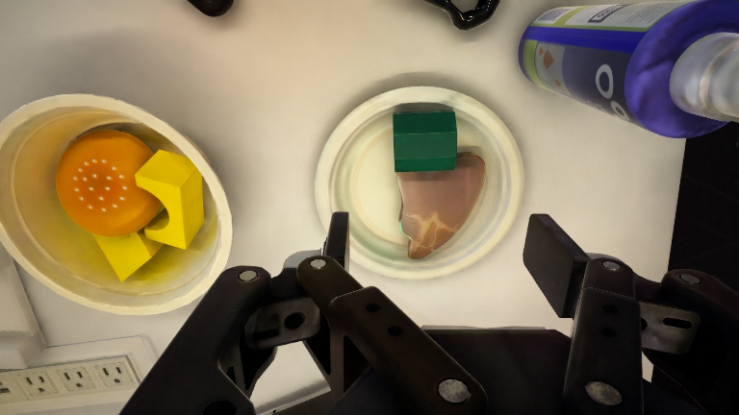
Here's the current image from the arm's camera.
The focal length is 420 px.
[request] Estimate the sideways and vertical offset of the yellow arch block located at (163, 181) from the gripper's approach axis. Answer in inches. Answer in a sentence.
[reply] Move the gripper 6.1 inches to the left and 0.6 inches down.
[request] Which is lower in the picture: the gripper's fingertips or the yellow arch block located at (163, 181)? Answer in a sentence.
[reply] In the picture, the gripper's fingertips appear lower than the yellow arch block located at (163, 181).
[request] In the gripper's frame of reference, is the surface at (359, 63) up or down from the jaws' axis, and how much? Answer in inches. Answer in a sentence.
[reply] The up/down move of the end effector in its own frame that lines it up with the surface at (359, 63) is 2.1 inches up.
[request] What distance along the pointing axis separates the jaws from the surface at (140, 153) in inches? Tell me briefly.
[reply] 4.8 inches along the approach axis.
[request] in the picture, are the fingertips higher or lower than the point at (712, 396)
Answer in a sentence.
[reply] The fingertips are higher in the picture.
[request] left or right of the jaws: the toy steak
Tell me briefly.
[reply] Right, I think.
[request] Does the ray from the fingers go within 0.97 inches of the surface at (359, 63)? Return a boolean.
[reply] false
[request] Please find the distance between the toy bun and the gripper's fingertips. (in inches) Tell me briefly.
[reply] Looks like 9.0 inches.
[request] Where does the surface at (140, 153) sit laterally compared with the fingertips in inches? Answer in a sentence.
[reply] It comes to 7.0 inches to the left.
